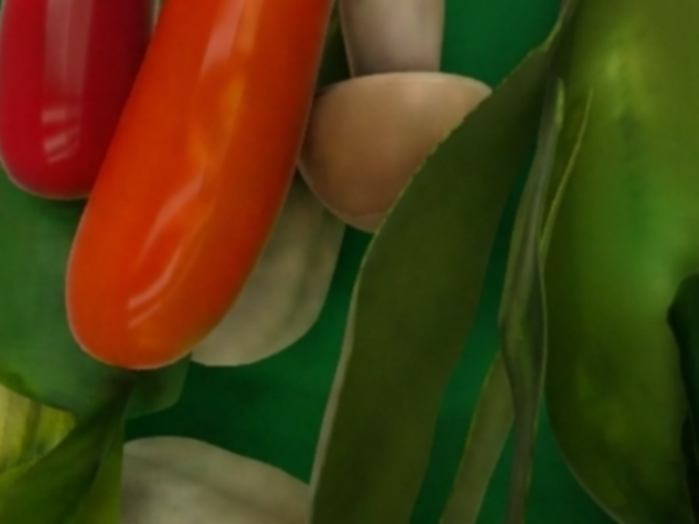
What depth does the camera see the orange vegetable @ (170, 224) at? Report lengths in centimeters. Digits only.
17.7
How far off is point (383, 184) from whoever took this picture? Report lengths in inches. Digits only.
7.8
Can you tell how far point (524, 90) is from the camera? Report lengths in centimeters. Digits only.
18.4
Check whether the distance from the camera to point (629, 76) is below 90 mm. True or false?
false
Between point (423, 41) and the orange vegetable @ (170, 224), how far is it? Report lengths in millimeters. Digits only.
79
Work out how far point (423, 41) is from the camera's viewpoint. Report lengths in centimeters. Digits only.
21.3
